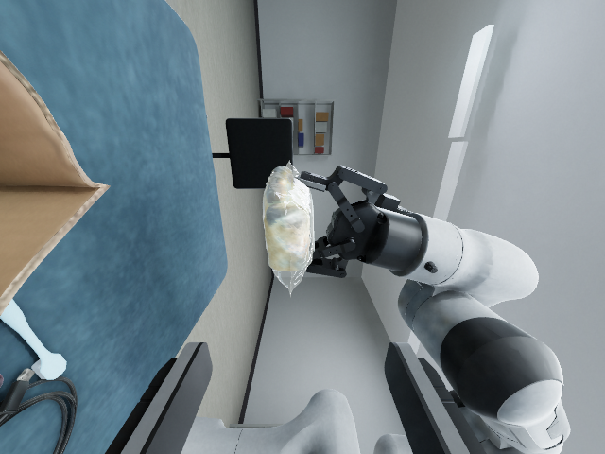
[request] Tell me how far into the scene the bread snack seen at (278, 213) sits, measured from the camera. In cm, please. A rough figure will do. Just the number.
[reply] 17
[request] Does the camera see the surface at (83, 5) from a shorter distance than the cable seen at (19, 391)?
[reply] no
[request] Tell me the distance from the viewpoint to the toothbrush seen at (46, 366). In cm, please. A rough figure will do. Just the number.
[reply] 21
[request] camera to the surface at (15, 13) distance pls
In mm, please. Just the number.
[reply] 199
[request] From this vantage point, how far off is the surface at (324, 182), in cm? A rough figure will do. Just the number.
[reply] 23
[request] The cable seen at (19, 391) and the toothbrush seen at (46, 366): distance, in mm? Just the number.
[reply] 22
